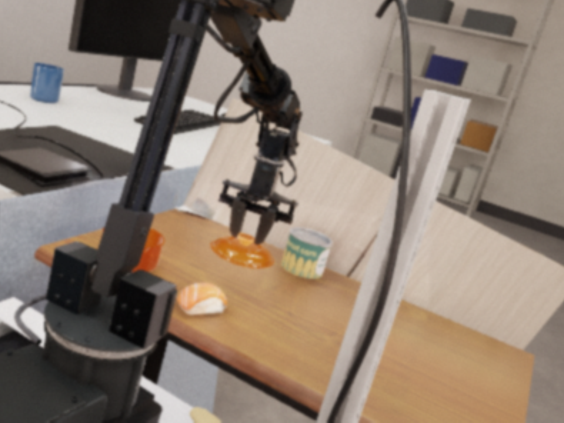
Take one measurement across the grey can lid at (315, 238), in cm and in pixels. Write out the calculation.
Physical size: about 6.9 cm
Edges: (290, 229), (332, 244)
Size in the image = sqrt((332 - 290)^2 + (244 - 229)^2) = 45 px
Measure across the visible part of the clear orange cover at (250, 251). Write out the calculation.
Physical size: about 8.6 cm
Edges: (211, 242), (274, 257)
Size in the image = sqrt((274 - 211)^2 + (257 - 242)^2) = 65 px
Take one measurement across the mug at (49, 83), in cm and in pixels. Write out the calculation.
Physical size: about 7.8 cm
Edges: (31, 81), (61, 85)
Size in the image = sqrt((61 - 31)^2 + (85 - 81)^2) = 30 px
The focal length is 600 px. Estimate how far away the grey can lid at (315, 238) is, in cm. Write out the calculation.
Distance = focal length * physical size / size in the image = 600 * 6.9 / 45 = 92.0 cm
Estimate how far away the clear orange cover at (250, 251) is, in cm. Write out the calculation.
Distance = focal length * physical size / size in the image = 600 * 8.6 / 65 = 79.4 cm
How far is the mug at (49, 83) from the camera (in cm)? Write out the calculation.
Distance = focal length * physical size / size in the image = 600 * 7.8 / 30 = 156.0 cm
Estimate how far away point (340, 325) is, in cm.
77.0
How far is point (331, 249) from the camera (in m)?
0.945
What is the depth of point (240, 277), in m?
0.841
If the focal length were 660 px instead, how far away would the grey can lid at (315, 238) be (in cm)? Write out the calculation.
Distance = focal length * physical size / size in the image = 660 * 6.9 / 45 = 101.2 cm
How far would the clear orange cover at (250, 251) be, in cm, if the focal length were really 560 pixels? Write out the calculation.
Distance = focal length * physical size / size in the image = 560 * 8.6 / 65 = 74.1 cm
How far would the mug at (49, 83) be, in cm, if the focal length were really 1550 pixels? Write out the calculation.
Distance = focal length * physical size / size in the image = 1550 * 7.8 / 30 = 403.0 cm
